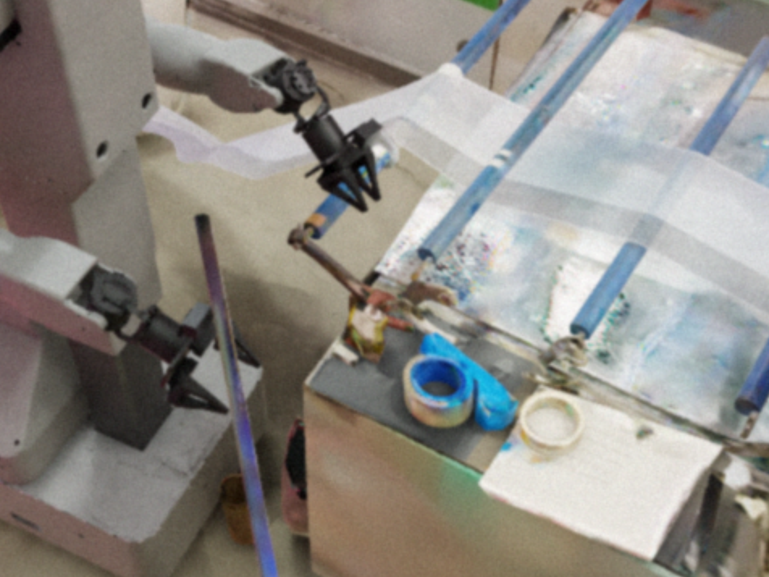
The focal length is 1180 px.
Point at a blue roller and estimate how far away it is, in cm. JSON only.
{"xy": [488, 36], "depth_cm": 222.8}
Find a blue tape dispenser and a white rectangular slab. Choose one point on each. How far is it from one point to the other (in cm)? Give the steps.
Blue tape dispenser: at (430, 409), depth ≈ 174.4 cm
White rectangular slab: at (585, 495), depth ≈ 168.6 cm
Gap across the image ≈ 24.9 cm
Depth gap = 174.4 - 168.6 = 5.8 cm
Total distance = √(gap across the image² + depth gap²) = √(24.9² + 5.8²) = 25.6 cm
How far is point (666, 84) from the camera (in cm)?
224.3
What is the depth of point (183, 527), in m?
2.391
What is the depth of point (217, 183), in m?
3.203
